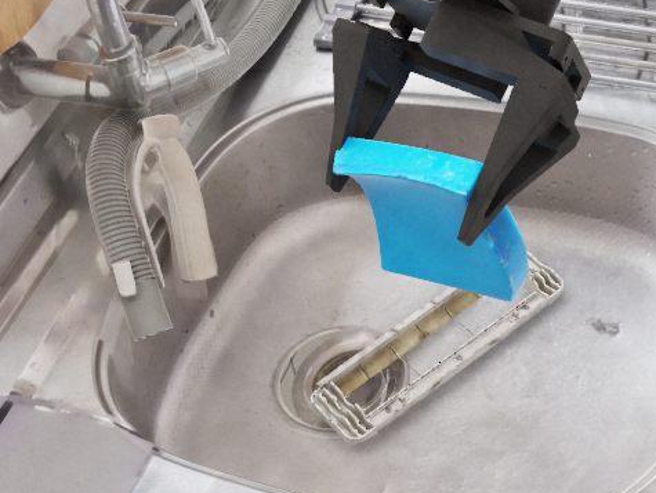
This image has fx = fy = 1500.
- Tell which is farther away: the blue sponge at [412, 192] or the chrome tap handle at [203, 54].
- The chrome tap handle is more distant.
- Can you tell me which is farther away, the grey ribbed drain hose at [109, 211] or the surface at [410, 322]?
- My answer is the surface at [410, 322].
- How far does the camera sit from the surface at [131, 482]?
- Estimated at 85.7 cm.
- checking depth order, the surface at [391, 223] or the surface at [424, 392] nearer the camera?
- It's the surface at [391, 223].
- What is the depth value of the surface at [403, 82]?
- The depth is 75.7 cm.
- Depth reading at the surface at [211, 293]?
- Estimated at 106.3 cm.
